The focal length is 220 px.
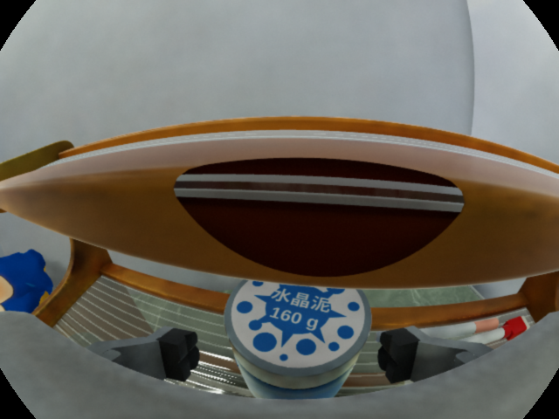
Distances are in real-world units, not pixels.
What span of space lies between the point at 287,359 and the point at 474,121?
551 millimetres

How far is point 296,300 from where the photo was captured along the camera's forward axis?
9.1 cm

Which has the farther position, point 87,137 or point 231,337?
point 87,137

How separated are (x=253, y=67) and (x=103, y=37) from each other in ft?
0.762

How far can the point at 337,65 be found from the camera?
10.06 inches

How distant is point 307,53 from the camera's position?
0.796 ft

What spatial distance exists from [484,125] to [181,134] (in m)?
0.539

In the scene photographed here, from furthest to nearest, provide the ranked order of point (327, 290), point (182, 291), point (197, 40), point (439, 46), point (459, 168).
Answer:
point (439, 46)
point (197, 40)
point (182, 291)
point (327, 290)
point (459, 168)

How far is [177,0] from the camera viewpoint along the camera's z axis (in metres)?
0.175

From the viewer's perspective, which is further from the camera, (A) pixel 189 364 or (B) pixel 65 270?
(B) pixel 65 270

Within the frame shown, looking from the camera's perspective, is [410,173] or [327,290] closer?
[410,173]

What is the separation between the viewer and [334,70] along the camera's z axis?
0.258m

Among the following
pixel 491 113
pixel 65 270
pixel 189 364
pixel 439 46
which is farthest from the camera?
pixel 65 270

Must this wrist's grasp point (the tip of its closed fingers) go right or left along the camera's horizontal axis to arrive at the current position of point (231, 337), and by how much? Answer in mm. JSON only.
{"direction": "left", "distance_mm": 22}

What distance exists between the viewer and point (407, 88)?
28.2cm

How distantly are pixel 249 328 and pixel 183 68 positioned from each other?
0.954ft

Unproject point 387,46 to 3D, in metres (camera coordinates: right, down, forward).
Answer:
(0.166, -0.251, 0.248)

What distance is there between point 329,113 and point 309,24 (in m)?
0.135

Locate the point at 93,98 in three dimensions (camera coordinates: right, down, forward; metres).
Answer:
(-0.263, -0.158, 0.207)

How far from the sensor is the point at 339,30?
0.231 m

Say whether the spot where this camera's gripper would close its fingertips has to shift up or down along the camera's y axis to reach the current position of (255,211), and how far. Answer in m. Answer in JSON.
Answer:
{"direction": "up", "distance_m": 0.058}

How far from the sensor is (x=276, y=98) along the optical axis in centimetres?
26.5

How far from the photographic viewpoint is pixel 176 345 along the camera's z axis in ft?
0.206

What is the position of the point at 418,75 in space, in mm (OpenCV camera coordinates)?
(235, -226, 274)

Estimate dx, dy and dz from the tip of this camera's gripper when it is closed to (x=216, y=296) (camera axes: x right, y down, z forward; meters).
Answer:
(-0.057, 0.014, 0.092)

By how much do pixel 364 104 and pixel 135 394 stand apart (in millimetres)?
358

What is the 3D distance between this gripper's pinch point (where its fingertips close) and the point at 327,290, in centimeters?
3.3
